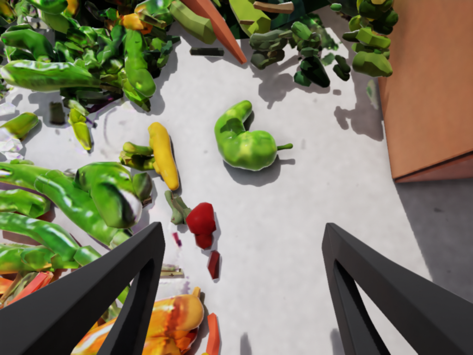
Question: Relative to my gripper, is pixel (418, 87) on the left or the right?
Answer: right

Question: I need the offset from my fingertips to pixel (19, 45) along my own left/right, up/down and forward/back axes. In millimeters, please.
Answer: 209 to the left, 54 up, 189 forward

Question: How far in the gripper's pointing direction does the glossy green pepper near (238, 154) lie beyond the fingertips? In millimeters, please. Digits only.
Answer: 104

Question: What vertical offset, in the gripper frame, lies between the loose orange pepper near (174, 320) and the gripper's approach axis? In millimeters, please.
Answer: 113 down

Question: Measured only along the gripper's pointing direction, how far away from the fingertips is the loose orange pepper near (174, 320)? In millimeters, please. Digits only.
Answer: 31

Question: Compute the lateral displacement of the loose orange pepper near (174, 320) from the center of the fingertips. In millimeters, please.
Answer: 49 to the left

